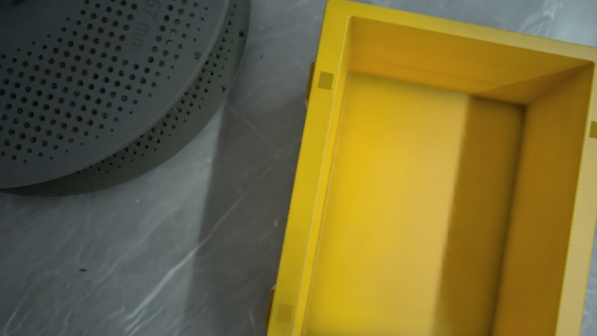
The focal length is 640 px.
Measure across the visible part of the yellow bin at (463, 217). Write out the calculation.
Physical size ~ 12.1 cm
Edge pixels: (290, 200), (592, 243)
Size in the image = sqrt((592 - 290)**2 + (243 - 200)**2) = 305 px
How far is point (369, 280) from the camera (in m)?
0.33
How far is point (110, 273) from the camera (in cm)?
32.2
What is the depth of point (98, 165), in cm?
32.0
